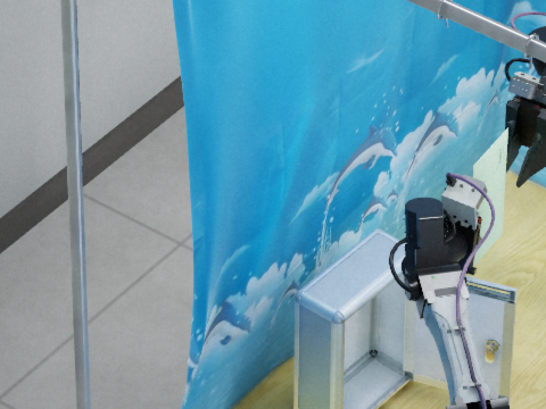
### How far is the point at (197, 30) from me, looking through this camera in m? Number only.
4.06

### ok so the point at (484, 194) and the point at (141, 249), which one is further away from the camera in this shot
point at (141, 249)

### how far past the point at (211, 55) is the point at (522, 295), depth-wise
I need it in m. Number only.
0.83

### Between the point at (13, 178) and the point at (238, 138), which is nearer the lens?
point at (238, 138)

### I need the actual distance from the point at (141, 249) to the point at (522, 295), not the on-screen one. I need it in m. Number only.
1.39

